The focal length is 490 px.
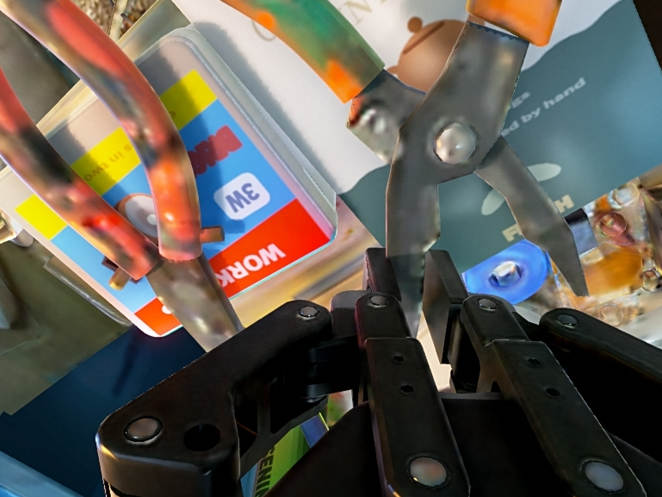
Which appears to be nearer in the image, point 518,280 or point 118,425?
point 118,425

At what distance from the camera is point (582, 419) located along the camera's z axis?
0.265ft

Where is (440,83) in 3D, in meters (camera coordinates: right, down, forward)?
(0.028, -0.043, 0.127)

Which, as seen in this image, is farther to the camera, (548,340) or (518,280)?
(518,280)

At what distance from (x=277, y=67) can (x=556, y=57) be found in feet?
0.28

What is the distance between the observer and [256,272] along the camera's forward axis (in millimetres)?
185

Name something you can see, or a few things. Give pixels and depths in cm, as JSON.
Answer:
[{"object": "red handled pliers", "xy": [95, 59], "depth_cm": 13.4}]

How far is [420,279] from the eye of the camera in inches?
6.27

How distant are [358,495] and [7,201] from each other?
161 mm

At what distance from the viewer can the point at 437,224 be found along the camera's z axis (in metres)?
0.15

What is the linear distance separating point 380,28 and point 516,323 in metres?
0.09

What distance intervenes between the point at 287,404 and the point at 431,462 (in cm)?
5.7

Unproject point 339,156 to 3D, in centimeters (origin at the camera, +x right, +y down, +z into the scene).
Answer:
(0.3, -3.2, 16.9)

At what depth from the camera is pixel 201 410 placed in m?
0.09

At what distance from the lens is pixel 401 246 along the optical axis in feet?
0.50

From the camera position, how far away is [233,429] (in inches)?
3.26

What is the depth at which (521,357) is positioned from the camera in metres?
0.10

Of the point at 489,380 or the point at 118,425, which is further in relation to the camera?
the point at 489,380
